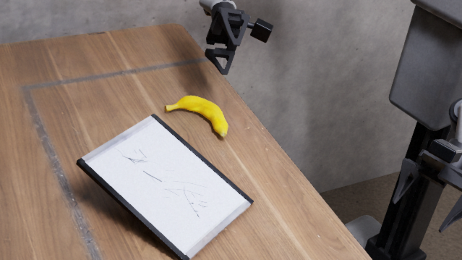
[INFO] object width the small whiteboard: 0.28 m.
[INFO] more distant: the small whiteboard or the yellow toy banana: The yellow toy banana.
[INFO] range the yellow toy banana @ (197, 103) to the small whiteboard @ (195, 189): 0.31 m.
